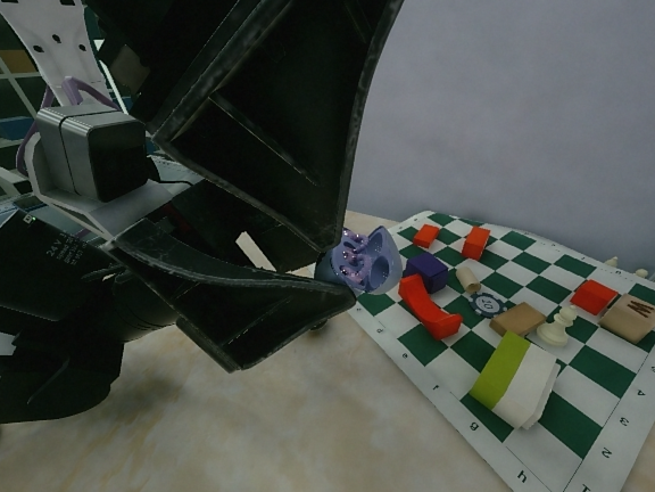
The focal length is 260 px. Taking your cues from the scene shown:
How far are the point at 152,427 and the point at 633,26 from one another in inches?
24.80

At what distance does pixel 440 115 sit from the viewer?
0.419m

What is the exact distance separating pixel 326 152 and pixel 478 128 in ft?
1.356

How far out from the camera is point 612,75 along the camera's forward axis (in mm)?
308

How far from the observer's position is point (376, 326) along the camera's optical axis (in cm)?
29.5

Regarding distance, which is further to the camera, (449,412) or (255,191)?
(449,412)

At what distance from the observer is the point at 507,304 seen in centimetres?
31.2

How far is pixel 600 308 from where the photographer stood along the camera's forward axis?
285mm

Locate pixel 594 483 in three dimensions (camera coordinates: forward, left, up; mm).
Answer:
(182, -186, -165)

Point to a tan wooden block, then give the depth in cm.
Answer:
(527, 319), 27.8 cm

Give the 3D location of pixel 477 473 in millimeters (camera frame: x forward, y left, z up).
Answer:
(192, -110, -167)

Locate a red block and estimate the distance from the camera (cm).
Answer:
(587, 293), 29.2 cm

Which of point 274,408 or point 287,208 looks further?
point 274,408

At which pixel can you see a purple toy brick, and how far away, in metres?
(417,265), 0.328 metres

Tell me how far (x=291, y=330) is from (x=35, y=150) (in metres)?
0.155

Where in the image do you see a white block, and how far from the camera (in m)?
[533,395], 0.201 m

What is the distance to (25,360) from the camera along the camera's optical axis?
0.580ft

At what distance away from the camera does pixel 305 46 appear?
0.242 feet

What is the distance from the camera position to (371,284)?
161 mm

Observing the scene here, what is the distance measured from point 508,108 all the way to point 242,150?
0.432 m

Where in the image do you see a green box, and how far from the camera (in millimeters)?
(495, 383), 209 millimeters

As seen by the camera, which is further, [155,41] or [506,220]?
[506,220]
